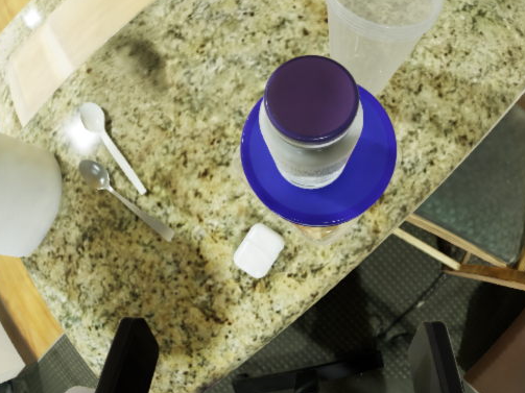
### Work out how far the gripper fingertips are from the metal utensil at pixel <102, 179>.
Straight-line range from the fingertips to the metal utensil: 41.1 cm.

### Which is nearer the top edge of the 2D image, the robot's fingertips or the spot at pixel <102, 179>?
The spot at pixel <102, 179> is nearer the top of the 2D image than the robot's fingertips.

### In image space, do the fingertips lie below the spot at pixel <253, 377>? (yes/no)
No.

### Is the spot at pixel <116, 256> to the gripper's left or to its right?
With respect to the fingers, the spot at pixel <116, 256> is located on the left.

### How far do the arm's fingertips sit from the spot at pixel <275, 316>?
The spot at pixel <275, 316> sits 30.5 cm from the gripper's fingertips.

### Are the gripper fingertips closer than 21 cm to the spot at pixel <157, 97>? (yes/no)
No.

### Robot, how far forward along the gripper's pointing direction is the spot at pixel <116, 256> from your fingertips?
To be level with the spot at pixel <116, 256>, the gripper must still advance 21.7 cm.

